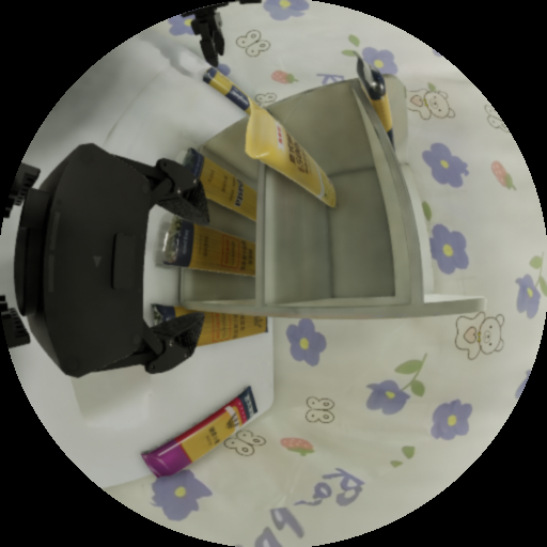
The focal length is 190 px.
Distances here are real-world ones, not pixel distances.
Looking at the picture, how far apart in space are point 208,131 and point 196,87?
161 mm

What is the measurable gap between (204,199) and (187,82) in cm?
44.7

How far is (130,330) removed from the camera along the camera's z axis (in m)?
0.062

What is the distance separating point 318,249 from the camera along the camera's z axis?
0.349 meters

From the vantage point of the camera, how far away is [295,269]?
0.260 metres

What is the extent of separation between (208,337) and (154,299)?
0.111m

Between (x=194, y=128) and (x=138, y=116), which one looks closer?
(x=138, y=116)

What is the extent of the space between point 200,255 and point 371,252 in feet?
1.087

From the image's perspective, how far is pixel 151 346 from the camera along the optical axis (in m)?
0.090

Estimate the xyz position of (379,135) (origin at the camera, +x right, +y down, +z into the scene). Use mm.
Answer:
(114, -148, 143)

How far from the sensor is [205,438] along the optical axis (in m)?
0.252

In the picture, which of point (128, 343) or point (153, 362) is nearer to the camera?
point (128, 343)

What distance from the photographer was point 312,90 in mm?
190

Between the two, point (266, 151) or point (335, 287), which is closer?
point (266, 151)

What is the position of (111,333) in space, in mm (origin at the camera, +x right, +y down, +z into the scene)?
(-62, 23, 51)

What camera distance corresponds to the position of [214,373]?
33.0cm

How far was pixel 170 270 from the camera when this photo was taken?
278 mm
